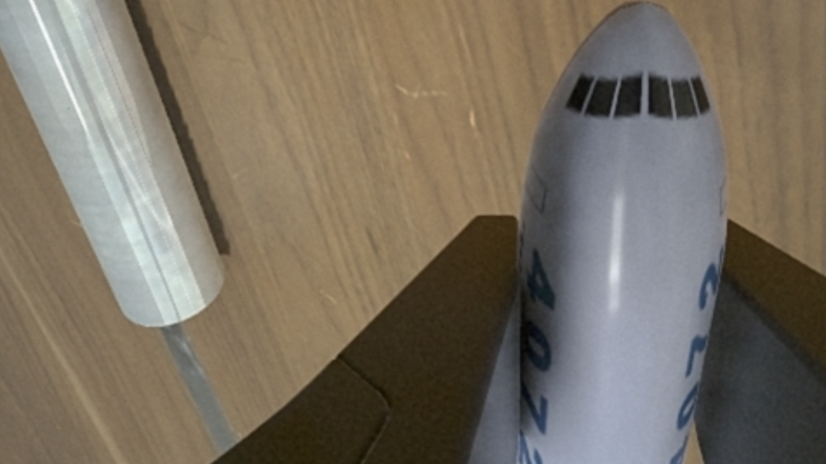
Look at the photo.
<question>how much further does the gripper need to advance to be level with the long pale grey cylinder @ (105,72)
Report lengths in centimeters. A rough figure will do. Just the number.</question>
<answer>26</answer>
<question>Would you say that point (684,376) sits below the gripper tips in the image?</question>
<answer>Yes.</answer>
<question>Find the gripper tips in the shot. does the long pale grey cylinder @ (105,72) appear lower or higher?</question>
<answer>Higher.</answer>
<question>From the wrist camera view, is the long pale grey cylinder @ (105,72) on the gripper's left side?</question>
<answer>Yes.</answer>
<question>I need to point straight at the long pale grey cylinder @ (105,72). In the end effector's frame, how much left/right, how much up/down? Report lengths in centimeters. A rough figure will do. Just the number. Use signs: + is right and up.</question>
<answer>[-14, -8]</answer>
